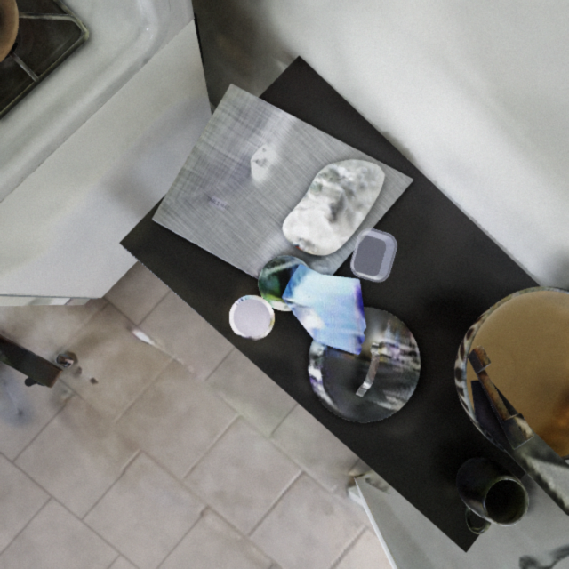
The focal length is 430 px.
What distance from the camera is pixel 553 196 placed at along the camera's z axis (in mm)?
663

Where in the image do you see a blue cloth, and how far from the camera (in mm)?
(335, 322), 809 mm

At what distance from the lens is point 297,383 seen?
0.82 metres

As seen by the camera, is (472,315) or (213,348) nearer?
(472,315)

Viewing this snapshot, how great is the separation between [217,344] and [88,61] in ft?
3.44

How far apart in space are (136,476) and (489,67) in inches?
60.82

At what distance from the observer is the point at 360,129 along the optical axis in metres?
0.86

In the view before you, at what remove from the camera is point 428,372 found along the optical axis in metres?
0.85

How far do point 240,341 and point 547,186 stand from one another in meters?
0.57

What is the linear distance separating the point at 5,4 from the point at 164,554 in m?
1.60

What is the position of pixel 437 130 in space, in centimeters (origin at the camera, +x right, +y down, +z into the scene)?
(26.1, -26.3, 73.4)

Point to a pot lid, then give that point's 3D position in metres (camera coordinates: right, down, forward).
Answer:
(392, 382), at (0.204, 0.186, 0.814)

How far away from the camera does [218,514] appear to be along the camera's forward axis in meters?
1.52

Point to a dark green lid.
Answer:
(274, 284)

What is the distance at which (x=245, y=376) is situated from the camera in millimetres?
1546

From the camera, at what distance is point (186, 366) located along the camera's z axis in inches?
60.14

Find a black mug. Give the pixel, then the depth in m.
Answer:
[508, 504], 0.798 m

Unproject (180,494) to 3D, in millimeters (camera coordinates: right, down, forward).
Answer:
(-362, 735, 1507)

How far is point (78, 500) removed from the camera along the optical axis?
1.47 metres

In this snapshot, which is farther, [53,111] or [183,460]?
[183,460]
